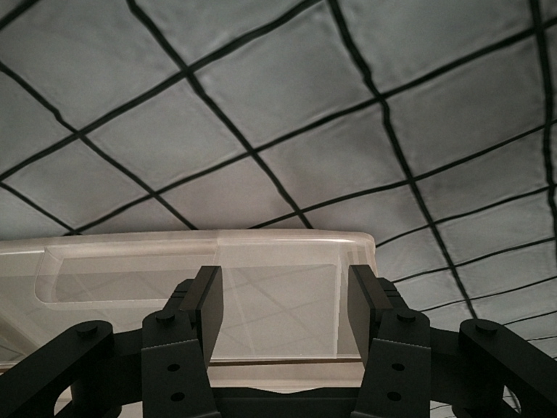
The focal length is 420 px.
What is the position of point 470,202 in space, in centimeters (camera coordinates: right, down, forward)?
(8.1, -0.3, 17.7)

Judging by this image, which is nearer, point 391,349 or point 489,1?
point 391,349

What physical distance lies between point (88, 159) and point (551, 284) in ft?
0.780

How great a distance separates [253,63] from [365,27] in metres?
0.035

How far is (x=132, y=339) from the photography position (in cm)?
11.2

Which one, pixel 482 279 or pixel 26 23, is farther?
pixel 482 279

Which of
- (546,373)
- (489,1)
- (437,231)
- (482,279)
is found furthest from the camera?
(482,279)

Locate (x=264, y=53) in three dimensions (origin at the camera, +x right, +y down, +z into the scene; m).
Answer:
(-0.004, -0.047, 0.127)

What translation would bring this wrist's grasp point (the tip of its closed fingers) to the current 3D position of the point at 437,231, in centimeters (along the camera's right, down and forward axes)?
(7.1, -2.0, 4.1)

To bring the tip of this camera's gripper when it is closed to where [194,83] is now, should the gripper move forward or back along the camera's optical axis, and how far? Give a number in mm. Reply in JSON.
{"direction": "back", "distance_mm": 18}

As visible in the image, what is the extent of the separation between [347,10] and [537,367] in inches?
3.94

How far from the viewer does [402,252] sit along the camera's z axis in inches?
8.09

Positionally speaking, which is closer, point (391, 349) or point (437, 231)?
point (391, 349)

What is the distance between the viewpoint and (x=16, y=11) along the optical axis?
0.116 m

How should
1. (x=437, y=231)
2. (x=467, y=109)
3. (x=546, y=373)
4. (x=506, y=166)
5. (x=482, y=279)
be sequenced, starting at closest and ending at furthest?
(x=546, y=373)
(x=467, y=109)
(x=506, y=166)
(x=437, y=231)
(x=482, y=279)

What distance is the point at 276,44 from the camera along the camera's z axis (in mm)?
125

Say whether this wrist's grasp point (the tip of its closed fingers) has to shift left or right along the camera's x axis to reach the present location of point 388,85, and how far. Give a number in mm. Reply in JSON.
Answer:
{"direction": "right", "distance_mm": 33}

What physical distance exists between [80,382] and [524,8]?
0.504 feet

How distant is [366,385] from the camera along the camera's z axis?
0.252ft

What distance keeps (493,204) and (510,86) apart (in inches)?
2.47

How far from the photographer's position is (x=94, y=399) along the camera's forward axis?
10.5cm

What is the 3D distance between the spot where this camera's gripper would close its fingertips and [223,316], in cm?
2.5

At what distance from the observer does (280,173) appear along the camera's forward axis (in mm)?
167

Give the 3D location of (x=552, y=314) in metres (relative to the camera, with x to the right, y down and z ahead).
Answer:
(0.163, 0.063, 0.250)

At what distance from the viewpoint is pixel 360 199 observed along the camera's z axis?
0.173 metres

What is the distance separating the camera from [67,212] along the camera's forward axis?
0.183 metres
